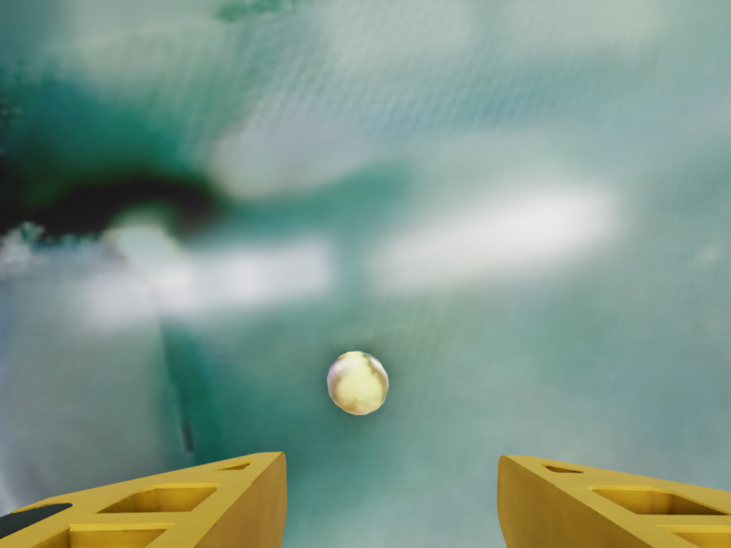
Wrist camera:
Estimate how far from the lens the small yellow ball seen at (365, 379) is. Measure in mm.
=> 100 millimetres
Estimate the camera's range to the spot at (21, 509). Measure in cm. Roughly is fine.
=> 4 centimetres
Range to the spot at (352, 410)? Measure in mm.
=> 101 millimetres
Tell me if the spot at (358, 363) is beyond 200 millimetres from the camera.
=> no
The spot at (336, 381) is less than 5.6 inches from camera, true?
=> yes
